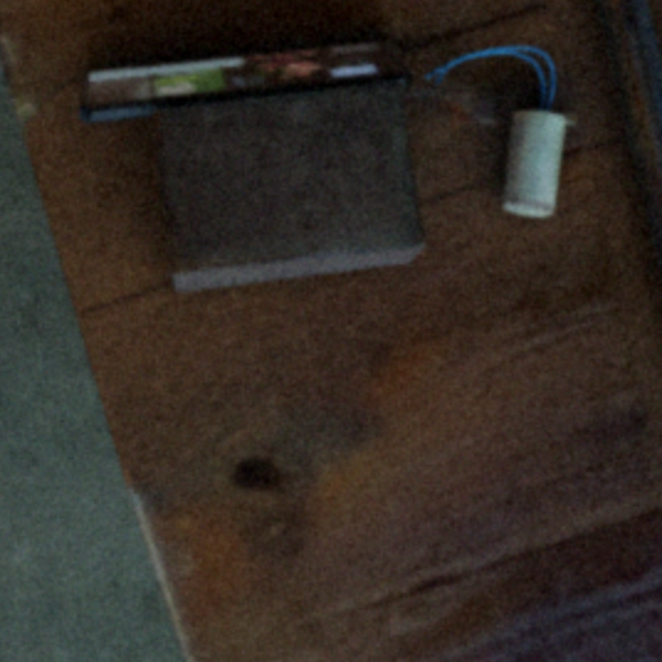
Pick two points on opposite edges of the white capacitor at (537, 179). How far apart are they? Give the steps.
Real size: about 5.6 cm
Opposite edges: (533, 216), (546, 111)
Size in the image = sqrt((546 - 533)^2 + (216 - 111)^2) = 106 px
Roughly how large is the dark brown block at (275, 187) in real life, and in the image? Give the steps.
Real size: about 12.6 cm
Opposite edges: (163, 201), (414, 170)
Size in the image = sqrt((414 - 163)^2 + (201 - 170)^2) = 253 px
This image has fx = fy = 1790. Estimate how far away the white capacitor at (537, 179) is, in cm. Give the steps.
Distance = focal length * real size / size in the image = 1790 * 5.6 / 106 = 94.6 cm
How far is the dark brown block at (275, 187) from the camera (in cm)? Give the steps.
Distance = focal length * real size / size in the image = 1790 * 12.6 / 253 = 89.1 cm
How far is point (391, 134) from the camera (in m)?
0.892
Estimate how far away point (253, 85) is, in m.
0.912
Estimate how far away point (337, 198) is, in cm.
88.7
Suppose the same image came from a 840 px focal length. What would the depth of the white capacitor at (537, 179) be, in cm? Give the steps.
Distance = focal length * real size / size in the image = 840 * 5.6 / 106 = 44.4 cm
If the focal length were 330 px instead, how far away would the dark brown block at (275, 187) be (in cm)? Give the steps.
Distance = focal length * real size / size in the image = 330 * 12.6 / 253 = 16.4 cm
